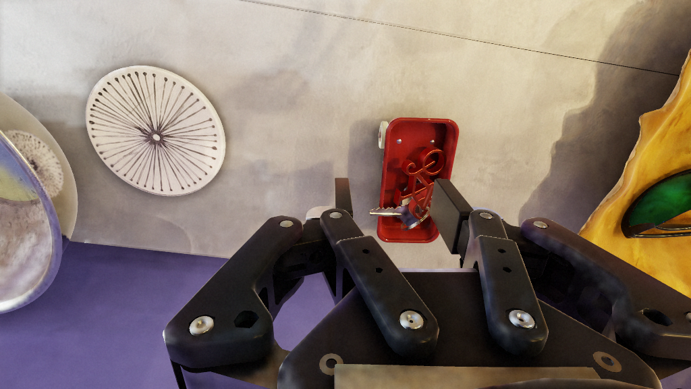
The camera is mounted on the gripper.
measured depth of point column 652, row 209	0.26 m
sensor-to-point column 596, row 300 distance	0.11 m
est. distance point column 596, row 300 to point column 327, row 38	0.21 m
sensor-to-point column 30, row 336 distance	0.25 m
point column 389, row 219 distance to camera	0.27 m
measured depth of point column 377, row 200	0.29 m
point column 327, row 38 z-depth	0.23 m
